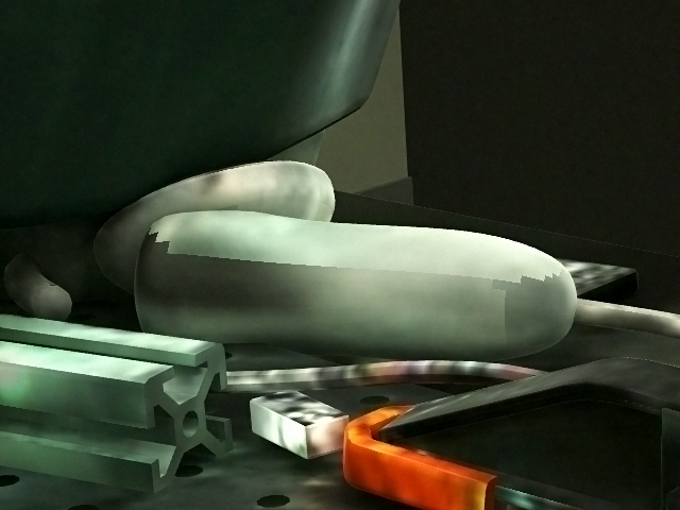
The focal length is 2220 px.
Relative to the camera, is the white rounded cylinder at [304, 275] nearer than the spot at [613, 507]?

No.

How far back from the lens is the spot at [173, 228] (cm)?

50.7 cm.

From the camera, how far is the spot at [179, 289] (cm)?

50.1 cm.

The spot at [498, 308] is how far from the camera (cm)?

48.4 cm.

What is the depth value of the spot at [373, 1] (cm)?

56.5 cm.

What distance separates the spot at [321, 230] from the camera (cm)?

50.4 cm.

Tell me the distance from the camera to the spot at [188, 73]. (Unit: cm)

50.2 cm.

